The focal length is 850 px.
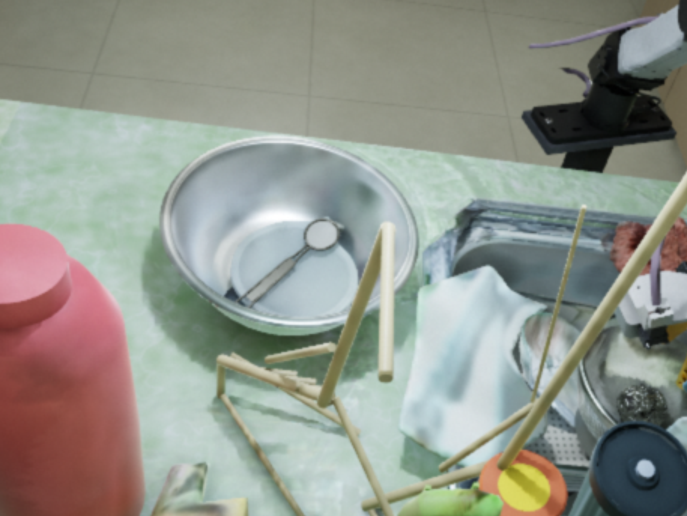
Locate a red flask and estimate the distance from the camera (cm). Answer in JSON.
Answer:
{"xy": [18, 364], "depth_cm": 53.1}

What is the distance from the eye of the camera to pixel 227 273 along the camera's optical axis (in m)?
0.92

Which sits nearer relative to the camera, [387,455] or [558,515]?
[558,515]

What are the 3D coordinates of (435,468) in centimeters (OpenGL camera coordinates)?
(8.5, -19.4, -78.5)

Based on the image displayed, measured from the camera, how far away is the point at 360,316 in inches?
22.42

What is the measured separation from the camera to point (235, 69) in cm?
252.7

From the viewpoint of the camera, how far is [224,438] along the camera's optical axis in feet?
2.58

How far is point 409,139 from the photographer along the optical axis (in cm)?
240.2

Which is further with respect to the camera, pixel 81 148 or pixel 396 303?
pixel 81 148

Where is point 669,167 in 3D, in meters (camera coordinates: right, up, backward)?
(0.973, 0.269, -2.453)

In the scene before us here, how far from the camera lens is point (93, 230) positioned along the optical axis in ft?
3.08

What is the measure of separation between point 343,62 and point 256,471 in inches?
79.41

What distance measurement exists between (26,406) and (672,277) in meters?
0.52

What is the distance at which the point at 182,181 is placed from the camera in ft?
2.90

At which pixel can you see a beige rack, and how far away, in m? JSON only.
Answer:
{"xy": [326, 397], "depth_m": 0.642}

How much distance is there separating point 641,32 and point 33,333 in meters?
0.76

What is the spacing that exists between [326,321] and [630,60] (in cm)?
51.0

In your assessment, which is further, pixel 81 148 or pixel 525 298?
pixel 81 148

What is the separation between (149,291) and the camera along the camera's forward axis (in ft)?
2.93
